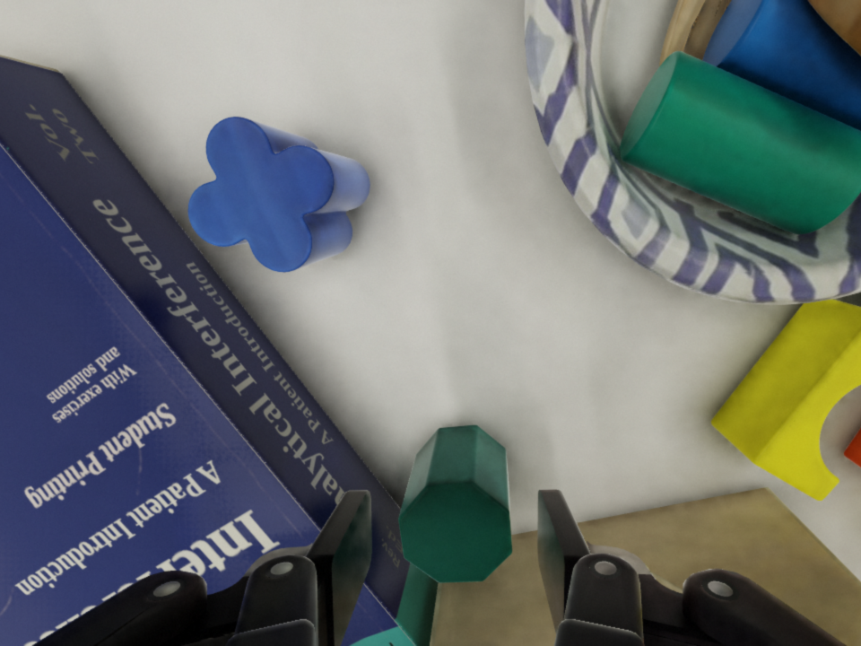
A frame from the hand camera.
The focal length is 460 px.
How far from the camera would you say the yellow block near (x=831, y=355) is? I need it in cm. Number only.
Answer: 14.6
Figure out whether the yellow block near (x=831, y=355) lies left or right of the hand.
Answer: right
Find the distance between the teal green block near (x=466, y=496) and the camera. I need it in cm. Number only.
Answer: 14.9
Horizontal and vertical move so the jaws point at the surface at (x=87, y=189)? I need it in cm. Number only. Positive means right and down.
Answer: (-11.2, -9.7)
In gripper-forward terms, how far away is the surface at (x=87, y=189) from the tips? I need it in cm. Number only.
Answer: 1.1
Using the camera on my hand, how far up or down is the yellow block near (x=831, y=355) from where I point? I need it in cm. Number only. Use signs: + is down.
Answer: -4.6
